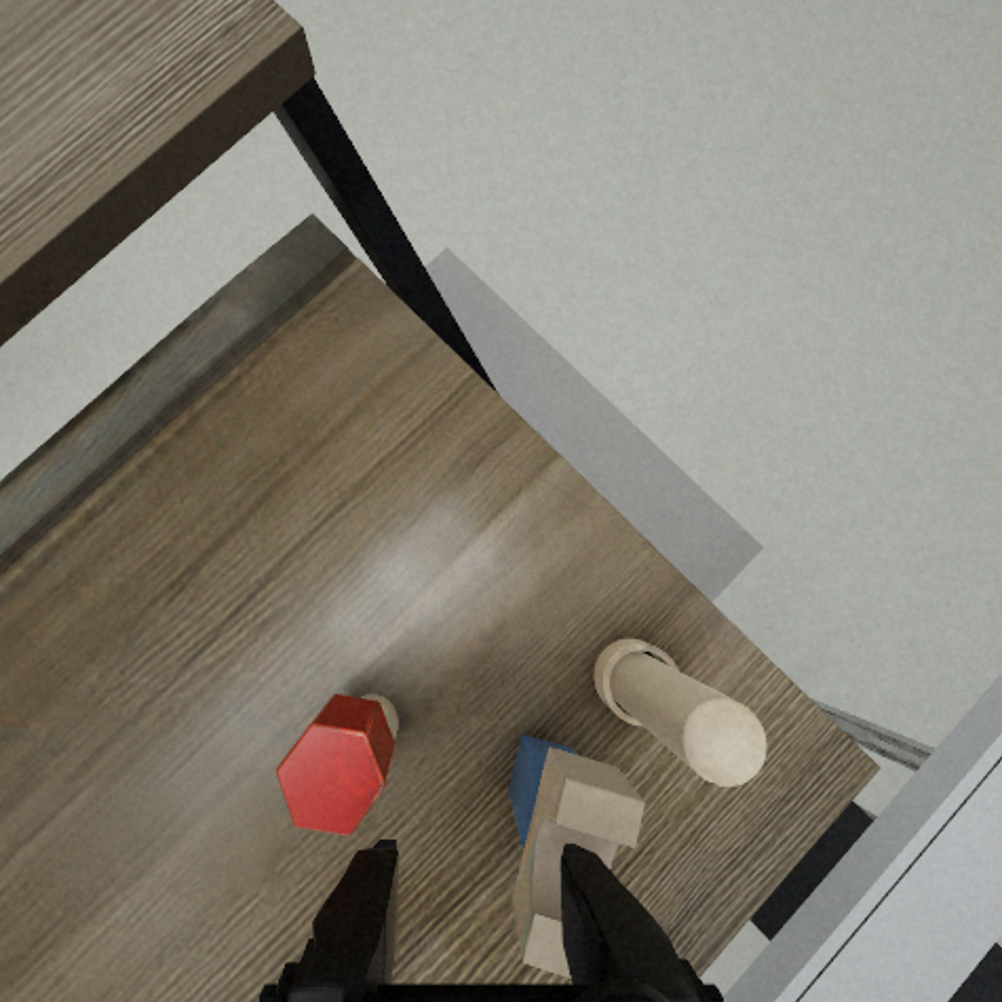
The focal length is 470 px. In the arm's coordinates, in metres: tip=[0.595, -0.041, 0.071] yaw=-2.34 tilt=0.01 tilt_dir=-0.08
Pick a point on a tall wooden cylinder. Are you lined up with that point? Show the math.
Tall wooden cylinder: at (733, 741)
Where the gripper would land: (463, 739)
Error right in the image ≈ 0.092 m
Error up in the image ≈ 0.033 m
Image right, in the arm's axes = (cos(yaw), sin(yaw)) = (cos(-2.34), sin(-2.34)) = (-0.696, -0.718)
Image up, in the arm's axes = (-sin(yaw), cos(yaw)) = (0.718, -0.696)
Move = error right × image right + error up × image up = 0.092 × (-0.696, -0.718) + 0.033 × (0.718, -0.696) = (-0.040, -0.089) m
New position = tip + move = (0.595, -0.041) + (-0.040, -0.089) = (0.555, -0.130) m
Distance to move = √((-0.040)² + (-0.089)²) = 0.098 m
Lined up (within 0.02 m)? 0.098 ≥ 0.02, so no
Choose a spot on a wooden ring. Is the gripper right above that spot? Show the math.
Wooden ring: at (604, 669)
Where the gripper would land: (463, 739)
Error right in the image ≈ 0.072 m
Error up in the image ≈ 0.039 m
Image right, in the arm's axes = (cos(yaw), sin(yaw)) = (cos(-2.34), sin(-2.34)) = (-0.696, -0.718)
Image up, in the arm's axes = (-sin(yaw), cos(yaw)) = (0.718, -0.696)
Move = error right × image right + error up × image up = 0.072 × (-0.696, -0.718) + 0.039 × (0.718, -0.696) = (-0.022, -0.079) m
New position = tip + move = (0.595, -0.041) + (-0.022, -0.079) = (0.573, -0.120) m
Distance to move = √((-0.022)² + (-0.079)²) = 0.082 m
Lined up (within 0.02 m)? 0.082 ≥ 0.02, so no
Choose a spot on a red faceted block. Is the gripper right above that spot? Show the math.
Red faceted block: at (315, 779)
Where the gripper would land: (463, 739)
Error right in the image ≈ -0.061 m
Error up in the image ≈ 0.012 m, after correcting for the viewing angle (in raw pixels, the point is below the landing spot)
Image right, in the arm's axes = (cos(yaw), sin(yaw)) = (cos(-2.34), sin(-2.34)) = (-0.696, -0.718)
Image up, in the arm's axes = (-sin(yaw), cos(yaw)) = (0.718, -0.696)
Move = error right × image right + error up × image up = -0.061 × (-0.696, -0.718) + 0.012 × (0.718, -0.696) = (0.051, 0.035) m
New position = tip + move = (0.595, -0.041) + (0.051, 0.035) = (0.646, -0.006) m
Distance to move = √(0.051² + 0.035²) = 0.062 m
Lined up (within 0.02 m)? 0.062 ≥ 0.02, so no
